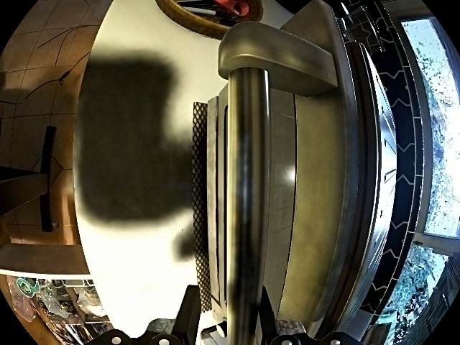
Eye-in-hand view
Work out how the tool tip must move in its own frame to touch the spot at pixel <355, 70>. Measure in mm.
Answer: The gripper should go 93 millimeters to the right, 147 millimeters up and 16 millimeters forward.
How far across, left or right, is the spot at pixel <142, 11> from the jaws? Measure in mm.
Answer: 156 millimeters to the left or so.
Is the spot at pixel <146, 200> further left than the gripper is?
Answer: yes
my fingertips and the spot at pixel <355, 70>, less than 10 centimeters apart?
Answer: no
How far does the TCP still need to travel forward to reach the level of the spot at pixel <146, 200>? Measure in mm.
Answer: That'd be 159 millimeters.
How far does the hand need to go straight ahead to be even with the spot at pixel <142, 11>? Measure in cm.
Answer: 13.9 centimeters.
